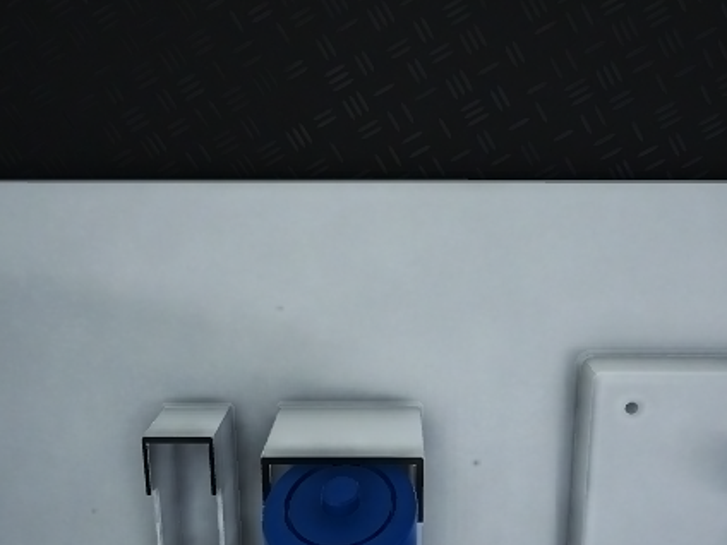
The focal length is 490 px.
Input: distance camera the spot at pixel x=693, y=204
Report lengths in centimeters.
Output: about 12.0 centimeters
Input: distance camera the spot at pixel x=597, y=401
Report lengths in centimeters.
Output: about 13.0 centimeters
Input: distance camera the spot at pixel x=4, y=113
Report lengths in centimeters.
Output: about 13.0 centimeters
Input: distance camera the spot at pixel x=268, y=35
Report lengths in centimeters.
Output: about 11.8 centimeters
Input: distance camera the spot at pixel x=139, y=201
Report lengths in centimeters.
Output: about 12.9 centimeters
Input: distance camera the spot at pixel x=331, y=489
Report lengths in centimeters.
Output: about 11.5 centimeters
